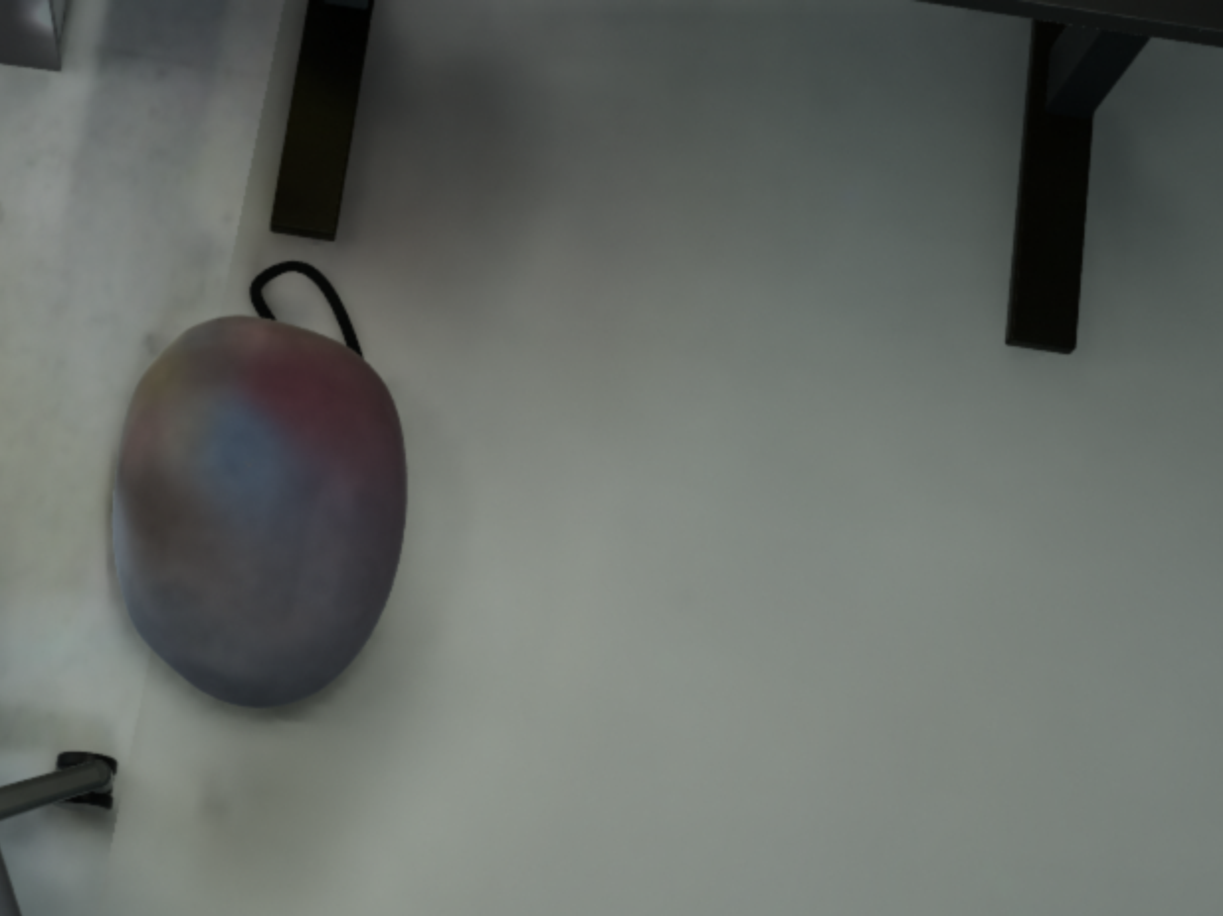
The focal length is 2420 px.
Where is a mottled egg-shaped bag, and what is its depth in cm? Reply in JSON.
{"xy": [272, 495], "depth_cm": 238.2}
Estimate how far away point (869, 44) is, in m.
2.698
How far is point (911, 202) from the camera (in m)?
2.650
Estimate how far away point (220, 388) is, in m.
2.416
